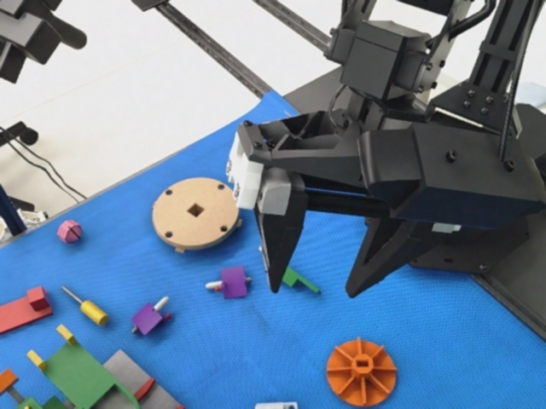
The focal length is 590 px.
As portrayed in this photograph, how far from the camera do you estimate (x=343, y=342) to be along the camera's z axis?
677mm

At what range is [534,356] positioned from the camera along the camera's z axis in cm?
65.6

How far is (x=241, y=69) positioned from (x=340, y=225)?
0.346 meters

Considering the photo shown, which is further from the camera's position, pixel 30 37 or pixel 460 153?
pixel 30 37

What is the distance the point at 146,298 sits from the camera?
0.722m

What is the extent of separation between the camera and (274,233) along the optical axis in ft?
1.119

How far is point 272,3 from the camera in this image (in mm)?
1074

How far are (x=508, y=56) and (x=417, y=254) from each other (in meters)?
0.333

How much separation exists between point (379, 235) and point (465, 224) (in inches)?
5.25

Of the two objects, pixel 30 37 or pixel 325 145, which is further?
pixel 30 37

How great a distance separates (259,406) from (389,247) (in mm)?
300

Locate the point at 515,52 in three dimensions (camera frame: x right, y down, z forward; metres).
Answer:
(0.250, -0.157, 0.604)

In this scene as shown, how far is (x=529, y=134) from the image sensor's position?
2.548 feet

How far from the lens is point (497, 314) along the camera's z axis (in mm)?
687

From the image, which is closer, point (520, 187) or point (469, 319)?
point (520, 187)

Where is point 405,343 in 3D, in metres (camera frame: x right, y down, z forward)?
(0.152, 0.160, 0.674)

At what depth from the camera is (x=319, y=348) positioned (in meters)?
0.674
